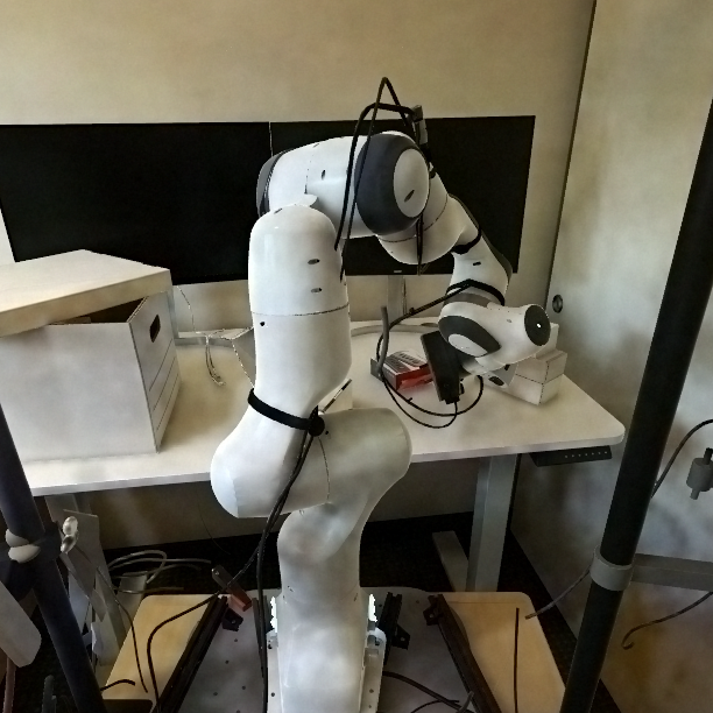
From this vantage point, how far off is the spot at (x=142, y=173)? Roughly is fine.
Looks like 125 centimetres.

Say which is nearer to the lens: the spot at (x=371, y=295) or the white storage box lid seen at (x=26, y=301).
It looks like the white storage box lid seen at (x=26, y=301) is nearer.

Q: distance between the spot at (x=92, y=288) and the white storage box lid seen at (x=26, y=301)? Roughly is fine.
About 11 centimetres apart.

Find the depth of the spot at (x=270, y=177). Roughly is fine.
64 centimetres from the camera.

